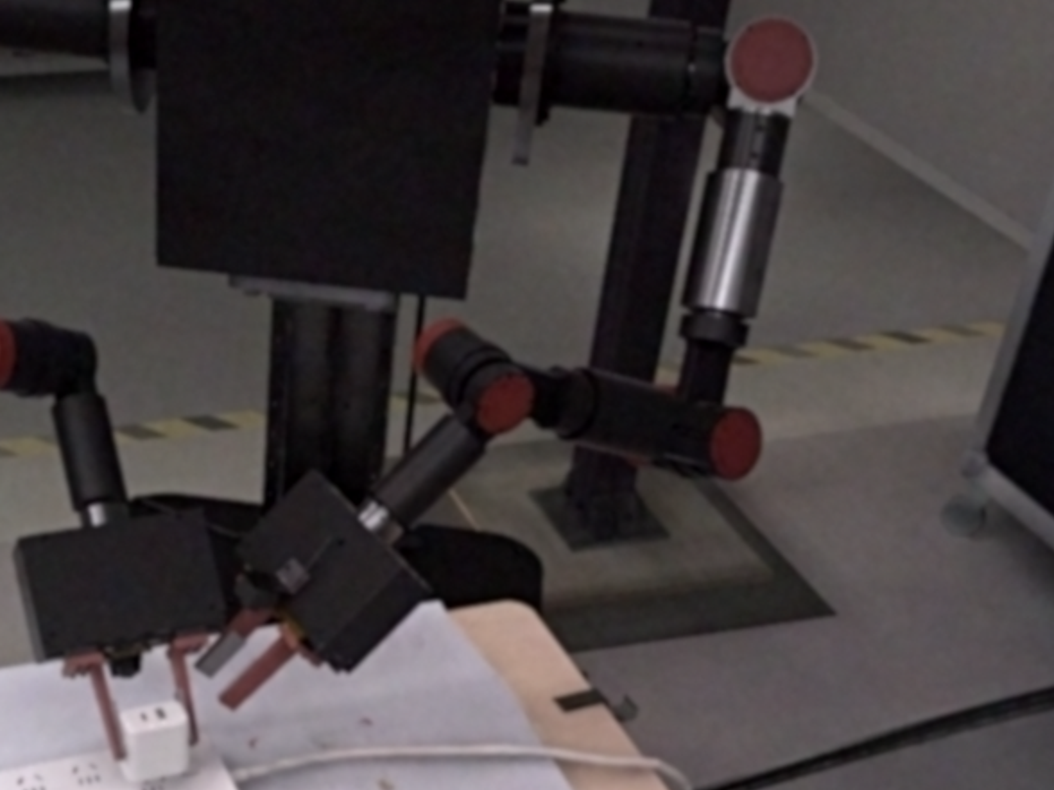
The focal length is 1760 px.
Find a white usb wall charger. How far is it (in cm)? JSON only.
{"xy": [164, 747], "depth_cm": 127.5}
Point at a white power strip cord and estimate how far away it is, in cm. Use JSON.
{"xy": [608, 758], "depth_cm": 141.5}
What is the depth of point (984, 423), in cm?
277.1
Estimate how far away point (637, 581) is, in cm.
272.1
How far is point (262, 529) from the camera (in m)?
1.354
